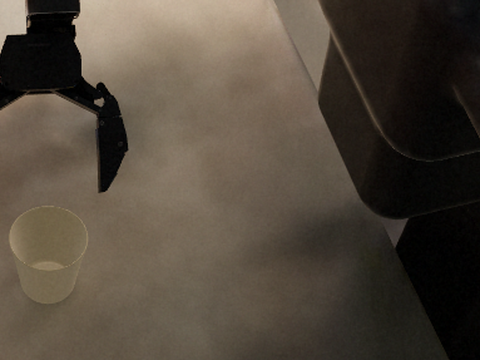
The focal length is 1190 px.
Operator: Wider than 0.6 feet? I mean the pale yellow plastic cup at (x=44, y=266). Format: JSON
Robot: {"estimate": false}
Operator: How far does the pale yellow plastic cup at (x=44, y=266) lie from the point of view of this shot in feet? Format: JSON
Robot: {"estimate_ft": 4.2}
